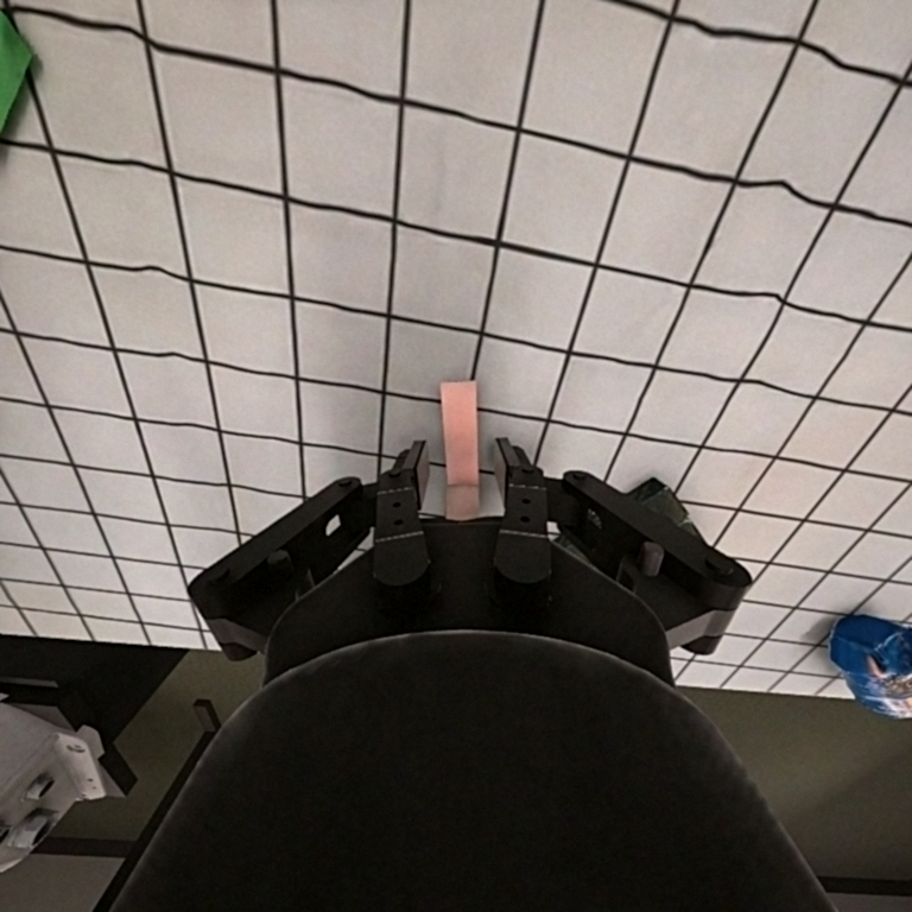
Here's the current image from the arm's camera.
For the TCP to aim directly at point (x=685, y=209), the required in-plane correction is 9.5 centimetres right and 11.1 centimetres up.
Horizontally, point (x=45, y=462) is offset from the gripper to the left.
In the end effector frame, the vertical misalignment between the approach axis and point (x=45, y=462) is 1.0 centimetres down.
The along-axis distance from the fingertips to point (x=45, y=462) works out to 1.4 centimetres.
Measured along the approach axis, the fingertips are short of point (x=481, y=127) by 1.5 centimetres.
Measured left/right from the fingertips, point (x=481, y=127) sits 0.7 centimetres right.
